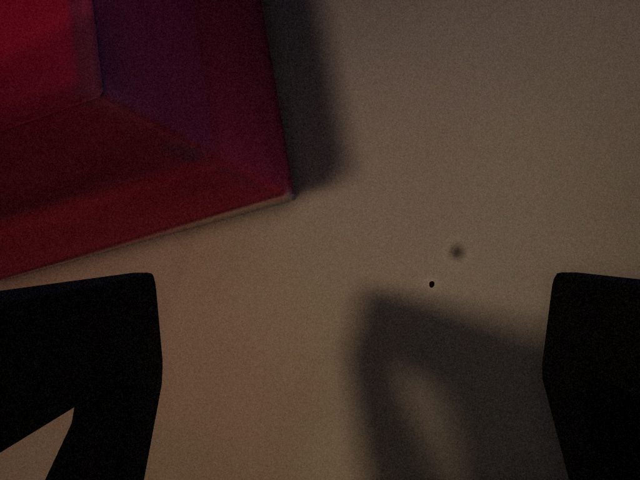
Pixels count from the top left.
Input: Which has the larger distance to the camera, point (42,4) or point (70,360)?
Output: point (42,4)
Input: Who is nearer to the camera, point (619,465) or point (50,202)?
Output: point (619,465)
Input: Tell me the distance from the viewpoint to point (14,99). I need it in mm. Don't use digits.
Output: ninety-two millimetres
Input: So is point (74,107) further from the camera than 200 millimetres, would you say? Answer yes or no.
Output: no
